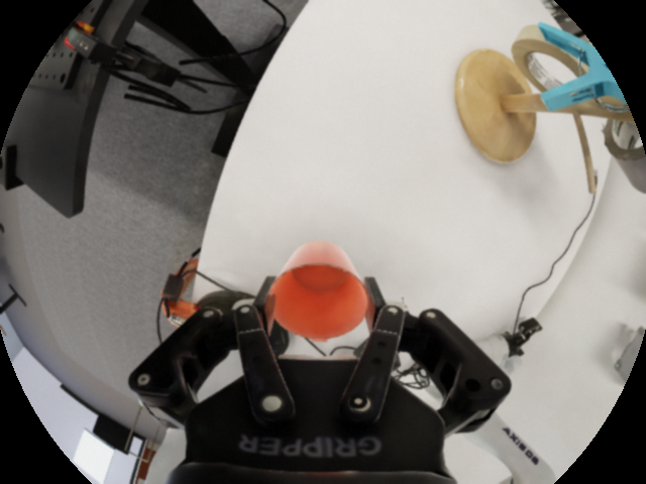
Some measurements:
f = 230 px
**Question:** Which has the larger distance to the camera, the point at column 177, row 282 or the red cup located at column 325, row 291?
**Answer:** I'd go with the point at column 177, row 282.

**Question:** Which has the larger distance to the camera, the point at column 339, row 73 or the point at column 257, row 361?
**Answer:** I'd go with the point at column 339, row 73.

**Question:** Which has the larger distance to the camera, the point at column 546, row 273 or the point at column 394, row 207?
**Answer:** I'd go with the point at column 546, row 273.

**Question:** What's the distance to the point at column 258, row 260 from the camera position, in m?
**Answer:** 0.282 m, roughly.

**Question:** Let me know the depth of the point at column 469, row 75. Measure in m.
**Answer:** 0.184 m.

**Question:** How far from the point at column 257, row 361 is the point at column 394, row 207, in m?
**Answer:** About 0.238 m apart.

